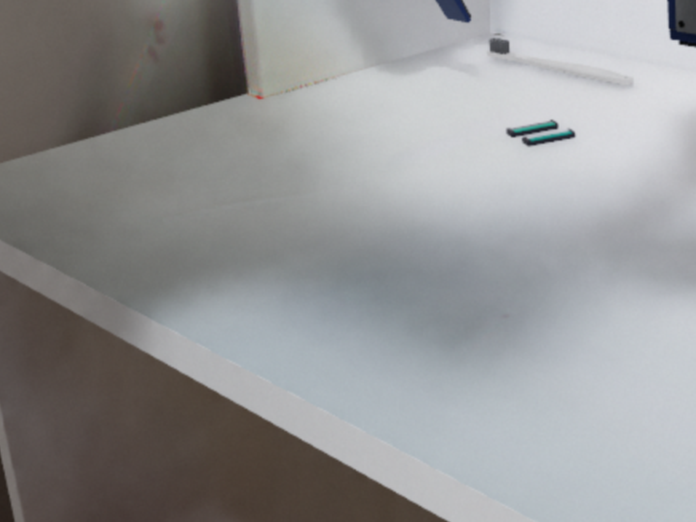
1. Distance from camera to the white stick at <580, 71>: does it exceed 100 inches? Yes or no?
No
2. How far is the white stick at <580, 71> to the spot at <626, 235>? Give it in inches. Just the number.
13.9
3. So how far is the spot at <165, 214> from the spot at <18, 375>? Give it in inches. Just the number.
9.3
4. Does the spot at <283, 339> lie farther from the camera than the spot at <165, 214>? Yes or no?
No
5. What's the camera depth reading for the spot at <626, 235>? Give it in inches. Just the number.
35.9
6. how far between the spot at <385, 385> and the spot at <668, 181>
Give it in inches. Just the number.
12.8
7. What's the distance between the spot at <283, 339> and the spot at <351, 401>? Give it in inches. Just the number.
3.5
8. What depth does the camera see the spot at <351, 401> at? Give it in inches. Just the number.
29.5
